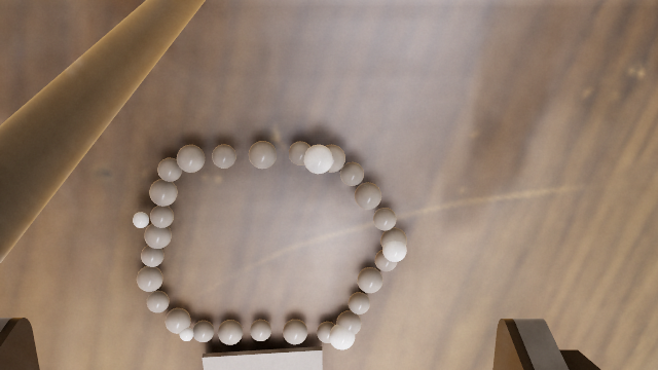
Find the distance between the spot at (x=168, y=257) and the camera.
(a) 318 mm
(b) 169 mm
(b)
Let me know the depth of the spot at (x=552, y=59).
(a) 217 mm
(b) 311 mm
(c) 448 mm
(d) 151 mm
(d)
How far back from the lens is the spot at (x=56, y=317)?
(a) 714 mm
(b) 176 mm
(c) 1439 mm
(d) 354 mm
(b)
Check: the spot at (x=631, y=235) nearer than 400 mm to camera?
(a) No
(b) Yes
(b)
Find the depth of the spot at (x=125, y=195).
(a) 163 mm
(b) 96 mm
(a)
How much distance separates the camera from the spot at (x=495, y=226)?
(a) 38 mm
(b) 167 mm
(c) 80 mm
(b)
